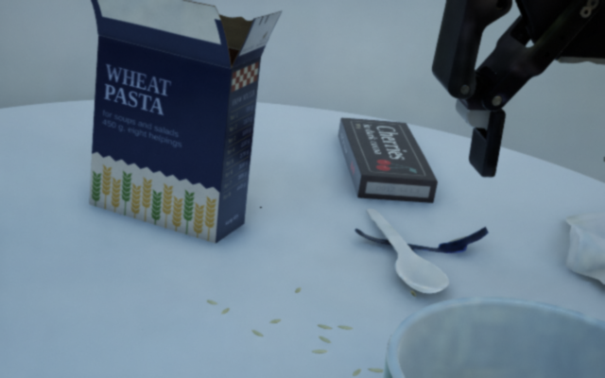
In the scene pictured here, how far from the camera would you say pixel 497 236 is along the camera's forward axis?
2.344 ft

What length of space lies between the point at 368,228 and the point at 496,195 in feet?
0.49

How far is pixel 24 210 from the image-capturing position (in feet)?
2.21

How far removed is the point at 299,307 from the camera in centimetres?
58.1

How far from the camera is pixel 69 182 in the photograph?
72.8 cm

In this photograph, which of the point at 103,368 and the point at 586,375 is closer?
the point at 586,375

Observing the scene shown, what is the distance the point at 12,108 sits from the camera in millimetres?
881

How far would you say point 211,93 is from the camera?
61.9cm

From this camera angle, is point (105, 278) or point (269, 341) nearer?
point (269, 341)

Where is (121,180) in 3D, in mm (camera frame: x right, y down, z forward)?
(-129, -6, 673)

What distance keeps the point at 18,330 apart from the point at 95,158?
18.3 centimetres

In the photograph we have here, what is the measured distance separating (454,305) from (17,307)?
0.27 meters

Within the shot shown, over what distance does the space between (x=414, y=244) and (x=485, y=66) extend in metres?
0.24

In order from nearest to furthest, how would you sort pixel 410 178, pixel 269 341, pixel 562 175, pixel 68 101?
pixel 269 341 → pixel 410 178 → pixel 562 175 → pixel 68 101

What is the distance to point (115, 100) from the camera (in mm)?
657

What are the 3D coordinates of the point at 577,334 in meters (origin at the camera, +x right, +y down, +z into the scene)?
(0.121, 0.064, 0.415)

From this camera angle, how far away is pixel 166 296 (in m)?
0.58
